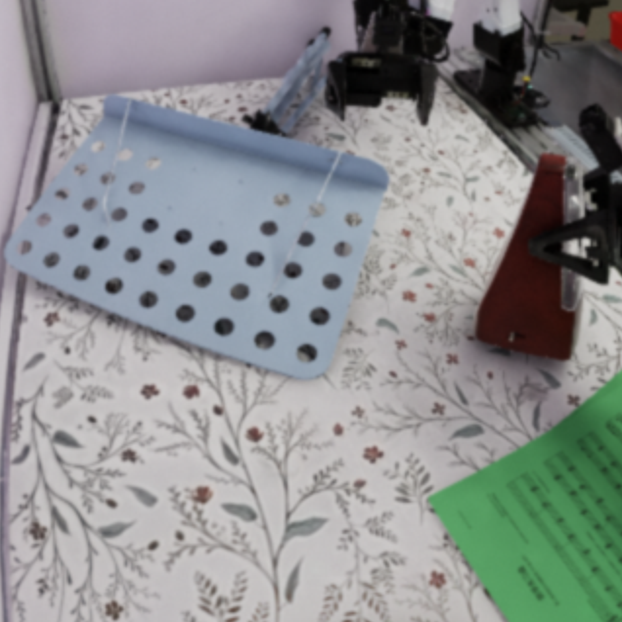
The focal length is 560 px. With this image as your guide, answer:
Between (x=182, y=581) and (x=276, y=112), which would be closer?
(x=182, y=581)

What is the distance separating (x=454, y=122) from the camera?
33.85 inches

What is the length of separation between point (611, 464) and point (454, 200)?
0.41m

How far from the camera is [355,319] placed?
593 mm

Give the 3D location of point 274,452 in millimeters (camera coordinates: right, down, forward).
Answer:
(-32, 128, 492)

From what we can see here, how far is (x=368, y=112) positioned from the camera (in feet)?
2.85

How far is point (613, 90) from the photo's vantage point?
0.96 metres

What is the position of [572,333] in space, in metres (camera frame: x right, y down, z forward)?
(0.251, 0.034, 0.510)

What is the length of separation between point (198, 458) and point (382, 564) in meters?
0.18

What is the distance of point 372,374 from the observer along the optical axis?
1.802 ft

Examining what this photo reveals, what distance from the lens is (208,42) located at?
2.987ft

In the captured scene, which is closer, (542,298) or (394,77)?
(542,298)

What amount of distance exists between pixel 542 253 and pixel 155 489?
1.288 feet

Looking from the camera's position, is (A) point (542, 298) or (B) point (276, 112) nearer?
(A) point (542, 298)

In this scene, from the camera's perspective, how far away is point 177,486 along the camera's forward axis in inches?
18.32

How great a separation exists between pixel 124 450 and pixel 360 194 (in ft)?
1.27

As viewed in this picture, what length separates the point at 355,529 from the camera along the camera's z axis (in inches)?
17.64
